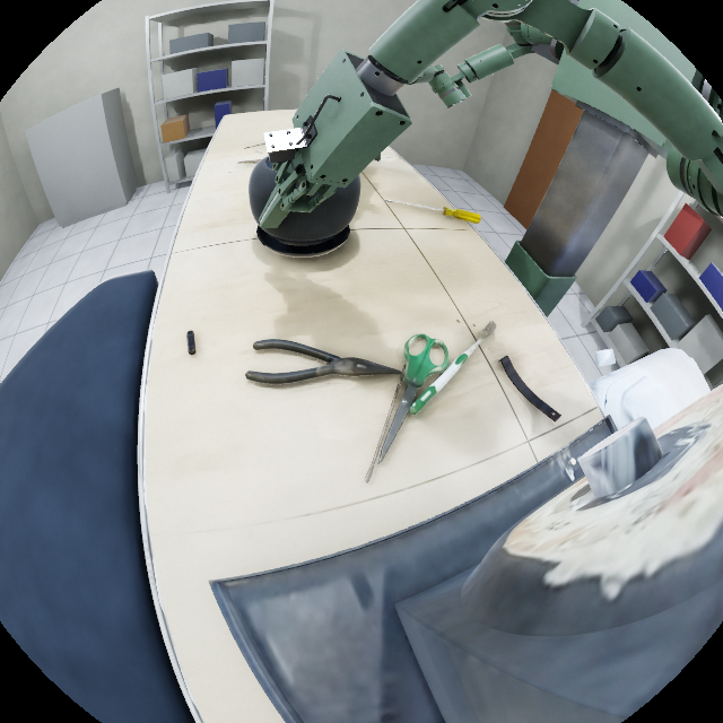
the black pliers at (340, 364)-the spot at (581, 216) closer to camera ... The black pliers at (340, 364).
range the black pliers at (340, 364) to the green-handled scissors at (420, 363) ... 3.6 inches.
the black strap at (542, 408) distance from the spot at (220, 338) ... 15.5 inches.
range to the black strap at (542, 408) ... 12.8 inches.
